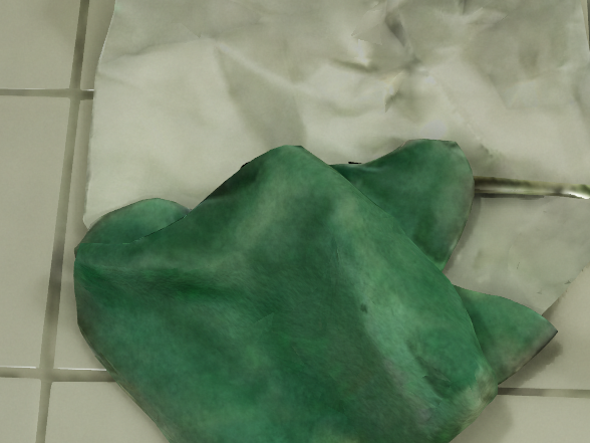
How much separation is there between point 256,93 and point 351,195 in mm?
88

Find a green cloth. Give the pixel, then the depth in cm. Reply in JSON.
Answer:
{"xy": [316, 359], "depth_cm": 47.6}

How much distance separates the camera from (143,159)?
523mm

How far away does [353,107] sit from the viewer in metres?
0.529

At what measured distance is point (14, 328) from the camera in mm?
502

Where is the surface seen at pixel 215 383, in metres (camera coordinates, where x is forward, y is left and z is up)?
(0.484, 0.027, -0.054)

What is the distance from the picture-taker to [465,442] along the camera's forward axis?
0.484m

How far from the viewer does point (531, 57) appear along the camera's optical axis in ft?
1.738

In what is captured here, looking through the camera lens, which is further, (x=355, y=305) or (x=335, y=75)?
(x=335, y=75)

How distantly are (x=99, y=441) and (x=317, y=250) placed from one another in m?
0.101

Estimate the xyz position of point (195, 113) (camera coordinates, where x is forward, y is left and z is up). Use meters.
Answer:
(0.531, 0.037, 0.040)

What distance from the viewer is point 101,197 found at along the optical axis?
1.696 feet

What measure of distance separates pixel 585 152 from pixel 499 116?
0.110 ft

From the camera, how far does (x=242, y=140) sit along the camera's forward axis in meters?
0.526

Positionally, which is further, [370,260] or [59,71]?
[59,71]

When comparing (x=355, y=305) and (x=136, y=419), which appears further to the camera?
(x=136, y=419)

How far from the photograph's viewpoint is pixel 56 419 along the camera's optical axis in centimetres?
48.9

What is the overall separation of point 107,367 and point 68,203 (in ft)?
0.216
